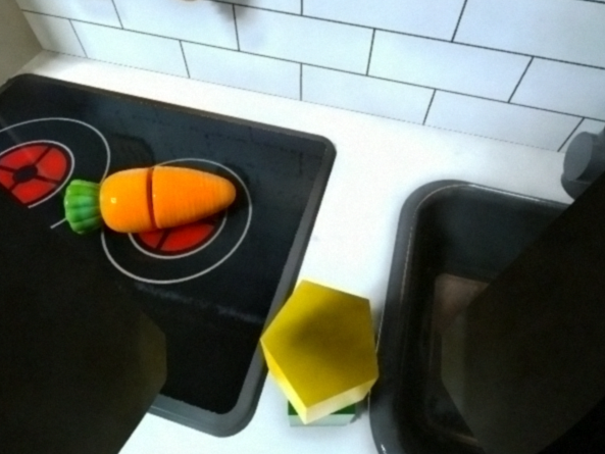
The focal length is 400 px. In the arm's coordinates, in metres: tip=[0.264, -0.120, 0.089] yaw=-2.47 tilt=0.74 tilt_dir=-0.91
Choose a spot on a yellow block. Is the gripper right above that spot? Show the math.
Yellow block: at (317, 359)
Going straight down, the gripper lands at: (303, 382)
Gap right in the image: about 0.005 m
Gap up in the image: about 0.006 m
Image right, in the arm's axes = (cos(yaw), sin(yaw)) = (cos(-2.47), sin(-2.47)) = (-0.783, -0.622)
Image up, in the arm's axes = (-sin(yaw), cos(yaw)) = (0.622, -0.783)
Move = gap right * image right + gap up * image up = 0.005 * (-0.783, -0.622) + 0.006 * (0.622, -0.783) = (0.000, -0.008) m
New position = tip + move = (0.264, -0.120) + (0.000, -0.008) = (0.264, -0.128) m
Length of the move = sqrt(0.000^2 + (-0.008)^2) = 0.008 m
Lined up (within 0.02 m)? 0.008 < 0.02, so yes
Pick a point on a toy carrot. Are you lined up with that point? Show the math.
Toy carrot: at (183, 188)
Going straight down, the gripper lands at: (303, 382)
Gap right in the image: about -0.068 m
Gap up in the image: about 0.105 m
Image right, in the arm's axes = (cos(yaw), sin(yaw)) = (cos(-2.47), sin(-2.47)) = (-0.783, -0.622)
Image up, in the arm's axes = (-sin(yaw), cos(yaw)) = (0.622, -0.783)
Move = gap right * image right + gap up * image up = -0.068 * (-0.783, -0.622) + 0.105 * (0.622, -0.783) = (0.119, -0.040) m
New position = tip + move = (0.264, -0.120) + (0.119, -0.040) = (0.383, -0.160) m
Length of the move = sqrt(0.119^2 + (-0.040)^2) = 0.126 m
Lined up (within 0.02 m)? 0.126 >= 0.02, so no
